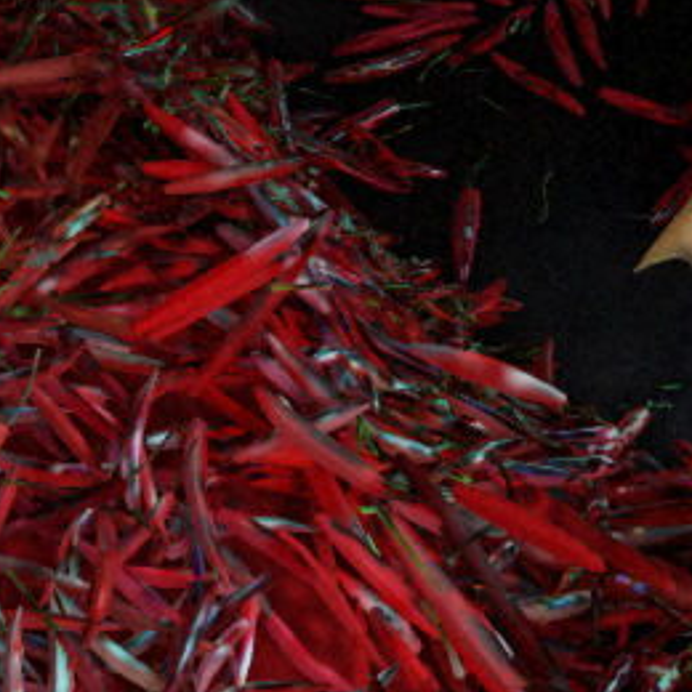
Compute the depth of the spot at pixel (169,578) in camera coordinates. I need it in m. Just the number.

4.08

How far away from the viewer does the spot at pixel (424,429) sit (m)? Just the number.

4.28

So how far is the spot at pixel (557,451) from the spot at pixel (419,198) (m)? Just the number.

0.37

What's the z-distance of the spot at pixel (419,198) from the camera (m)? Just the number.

4.67

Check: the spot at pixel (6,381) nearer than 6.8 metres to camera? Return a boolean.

True

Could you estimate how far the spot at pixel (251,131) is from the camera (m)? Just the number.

4.34

